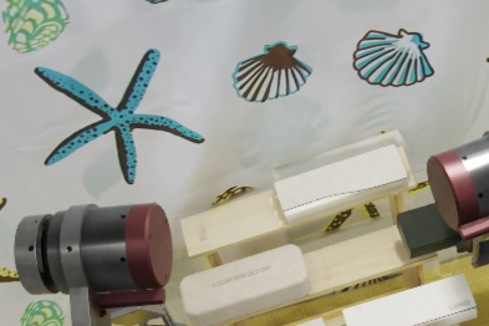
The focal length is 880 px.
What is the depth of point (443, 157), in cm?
70.3
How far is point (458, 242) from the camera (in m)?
1.07
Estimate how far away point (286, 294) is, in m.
1.09
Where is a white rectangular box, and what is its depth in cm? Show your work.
Location: (324, 183)
Endpoints: (281, 204), (403, 164)
Apparent span = sqrt((403 - 281)^2 + (204 - 164)^2) = 128 px
True span ≈ 15.9 cm
Depth = focal length * true span / apparent span = 880 * 15.9 / 128 = 109.3 cm
